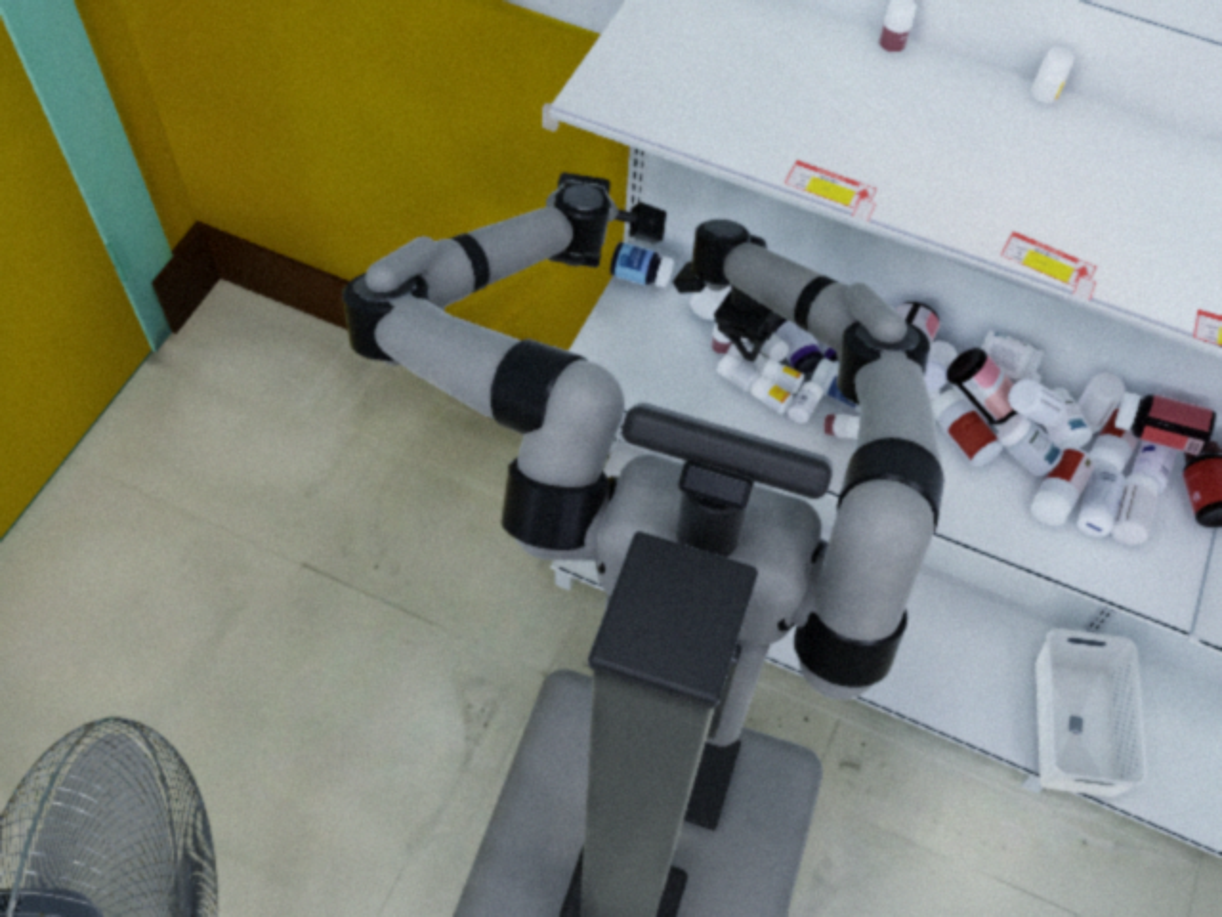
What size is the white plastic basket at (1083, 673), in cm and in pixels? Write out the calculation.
True size ≈ 26.0 cm
Edge pixels: (1088, 632), (1094, 794)
Size in pixels = √((1094 - 1088)² + (794 - 632)²) = 162 px
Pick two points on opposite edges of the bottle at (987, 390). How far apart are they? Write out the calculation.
True size ≈ 11.0 cm
Edge pixels: (957, 355), (1011, 417)
Size in pixels = √((1011 - 957)² + (417 - 355)²) = 82 px
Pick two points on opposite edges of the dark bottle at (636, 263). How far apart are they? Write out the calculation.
True size ≈ 6.8 cm
Edge pixels: (613, 257), (658, 270)
Size in pixels = √((658 - 613)² + (270 - 257)²) = 47 px
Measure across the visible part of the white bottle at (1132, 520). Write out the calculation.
True size ≈ 7.8 cm
Edge pixels: (1126, 542), (1143, 485)
Size in pixels = √((1143 - 1126)² + (542 - 485)²) = 59 px
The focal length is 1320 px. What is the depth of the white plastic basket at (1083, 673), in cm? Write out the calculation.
Distance = focal length · true size / size in pixels = 1320 · 26.0 / 162 = 211.9 cm
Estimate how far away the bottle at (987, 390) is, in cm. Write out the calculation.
Distance = focal length · true size / size in pixels = 1320 · 11.0 / 82 = 177.1 cm
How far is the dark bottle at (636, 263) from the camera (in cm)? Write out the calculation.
Distance = focal length · true size / size in pixels = 1320 · 6.8 / 47 = 191.0 cm
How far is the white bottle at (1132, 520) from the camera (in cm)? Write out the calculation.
Distance = focal length · true size / size in pixels = 1320 · 7.8 / 59 = 174.5 cm
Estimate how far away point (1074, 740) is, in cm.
219.1
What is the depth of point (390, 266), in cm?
132.5
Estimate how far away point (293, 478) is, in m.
2.535
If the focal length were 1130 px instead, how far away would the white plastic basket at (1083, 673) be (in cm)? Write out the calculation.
Distance = focal length · true size / size in pixels = 1130 · 26.0 / 162 = 181.4 cm
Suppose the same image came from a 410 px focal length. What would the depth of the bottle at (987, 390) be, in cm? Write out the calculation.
Distance = focal length · true size / size in pixels = 410 · 11.0 / 82 = 55.0 cm
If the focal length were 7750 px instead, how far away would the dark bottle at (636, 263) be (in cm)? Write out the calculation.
Distance = focal length · true size / size in pixels = 7750 · 6.8 / 47 = 1121.3 cm
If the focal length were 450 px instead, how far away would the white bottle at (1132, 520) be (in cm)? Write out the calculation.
Distance = focal length · true size / size in pixels = 450 · 7.8 / 59 = 59.5 cm
